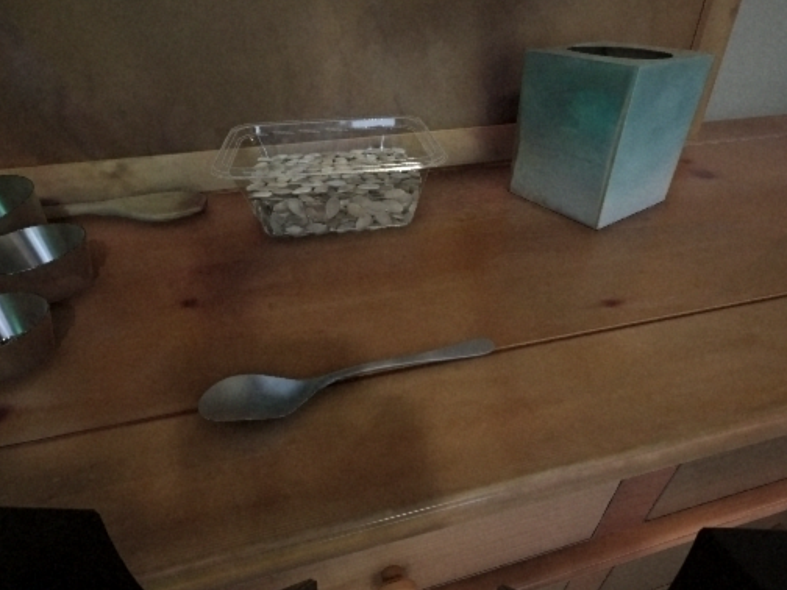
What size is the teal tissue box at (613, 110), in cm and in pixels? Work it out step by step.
Physical size ~ 17.8 cm
Edges: (598, 229), (622, 42)
Size in pixels = sqrt((622 - 598)**2 + (229 - 42)**2) = 189 px
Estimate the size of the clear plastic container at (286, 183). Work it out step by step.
Physical size ~ 15.6 cm
Edges: (234, 181), (429, 169)
Size in pixels = sqrt((429 - 234)**2 + (181 - 169)**2) = 195 px
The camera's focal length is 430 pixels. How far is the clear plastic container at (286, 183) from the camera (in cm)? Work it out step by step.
Depth = focal length * physical size / size in pixels = 430 * 15.6 / 195 = 34.4 cm
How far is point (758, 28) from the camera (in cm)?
62.5
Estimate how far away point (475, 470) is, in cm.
20.4
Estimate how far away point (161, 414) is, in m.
0.231
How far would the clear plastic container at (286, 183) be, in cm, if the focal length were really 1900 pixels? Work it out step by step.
Depth = focal length * physical size / size in pixels = 1900 * 15.6 / 195 = 152.0 cm
